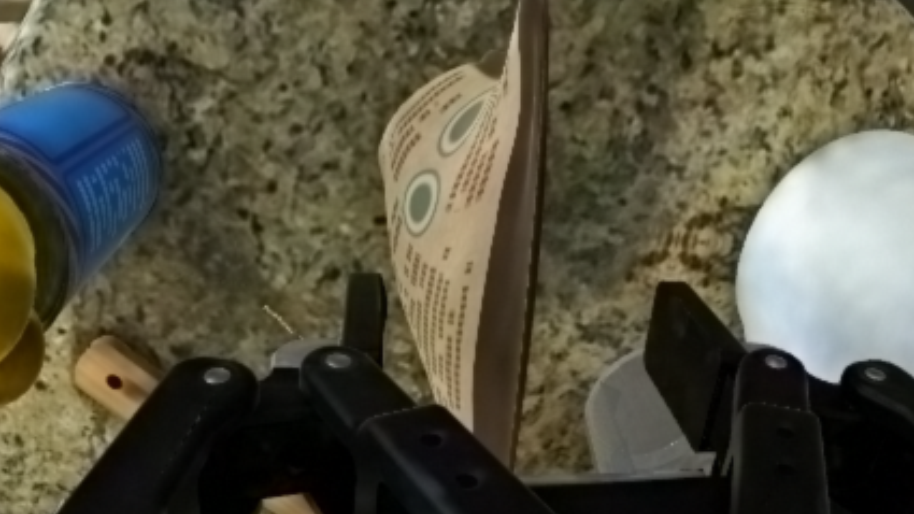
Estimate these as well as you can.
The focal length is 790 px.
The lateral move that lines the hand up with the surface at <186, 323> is 120 mm left.
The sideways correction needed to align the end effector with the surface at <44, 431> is 205 mm left.
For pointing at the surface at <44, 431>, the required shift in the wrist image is down.
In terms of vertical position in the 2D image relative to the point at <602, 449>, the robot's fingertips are further up.
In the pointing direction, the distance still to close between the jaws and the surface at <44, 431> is 163 mm.
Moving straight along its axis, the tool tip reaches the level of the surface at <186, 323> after 165 mm.
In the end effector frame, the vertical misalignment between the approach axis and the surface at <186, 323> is 87 mm down.
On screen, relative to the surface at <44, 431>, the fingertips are higher.
